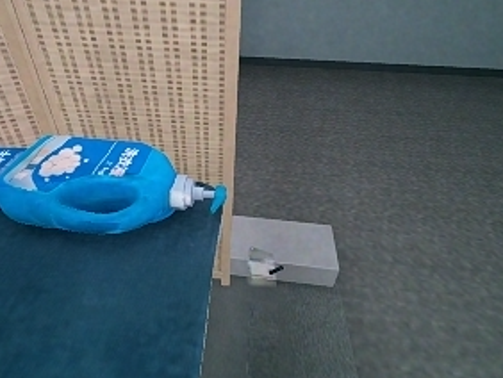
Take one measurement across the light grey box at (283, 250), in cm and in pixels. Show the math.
True size ≈ 24.0 cm
Opposite edges: (281, 279), (287, 221)
Size in the image = √((287 − 281)² + (279 − 221)²) = 58 px
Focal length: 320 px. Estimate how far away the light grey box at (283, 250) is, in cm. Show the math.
Distance from the camera = focal length × true size ÷ size in the image = 320 × 24.0 ÷ 58 = 132.4 cm
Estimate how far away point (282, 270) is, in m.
1.189
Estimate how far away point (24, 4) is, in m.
0.654
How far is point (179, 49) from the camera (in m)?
0.683
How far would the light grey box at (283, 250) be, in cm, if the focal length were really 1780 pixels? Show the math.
Distance from the camera = focal length × true size ÷ size in the image = 1780 × 24.0 ÷ 58 = 736.6 cm
